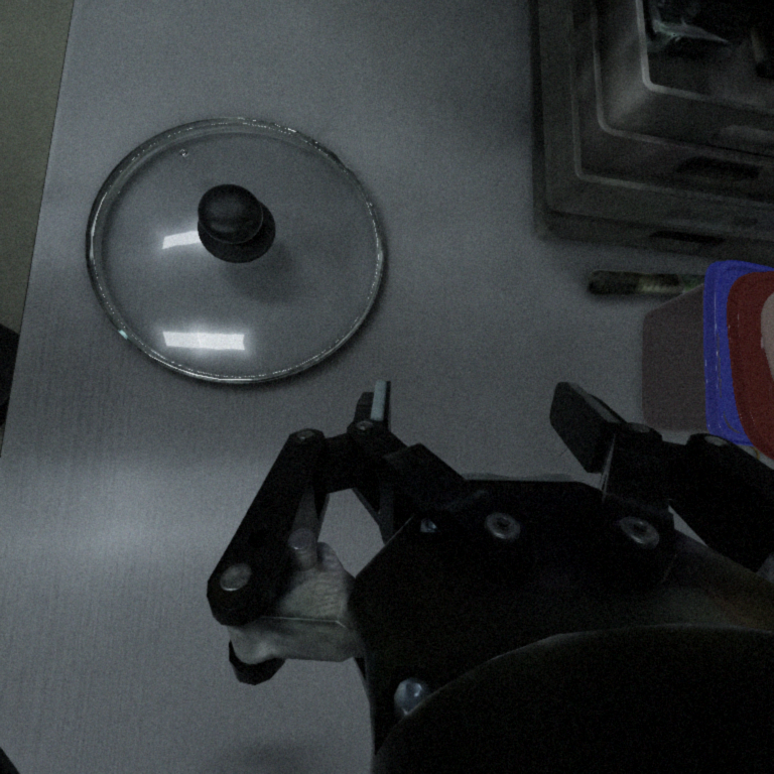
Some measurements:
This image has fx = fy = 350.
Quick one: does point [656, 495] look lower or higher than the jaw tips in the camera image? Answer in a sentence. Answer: In the camera image, point [656, 495] appears lower than the jaw tips.
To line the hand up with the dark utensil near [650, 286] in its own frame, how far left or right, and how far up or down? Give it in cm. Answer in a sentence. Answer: The in-plane displacement from the gripper axis to the dark utensil near [650, 286] amounts to 22.4 cm to the right and 1.4 cm up.
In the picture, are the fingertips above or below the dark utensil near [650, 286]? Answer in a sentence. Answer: The fingertips appear below the dark utensil near [650, 286] in the picture.
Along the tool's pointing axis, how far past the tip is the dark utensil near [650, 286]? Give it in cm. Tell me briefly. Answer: 22.5 cm ahead.
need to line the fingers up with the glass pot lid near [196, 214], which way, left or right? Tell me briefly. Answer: left
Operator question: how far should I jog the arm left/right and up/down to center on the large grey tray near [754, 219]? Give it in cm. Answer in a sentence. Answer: I'd say 29.4 cm to the right and 7.7 cm up.
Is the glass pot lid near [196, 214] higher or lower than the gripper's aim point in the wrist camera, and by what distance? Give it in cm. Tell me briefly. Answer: 8.0 cm up relative to the gripper axis.
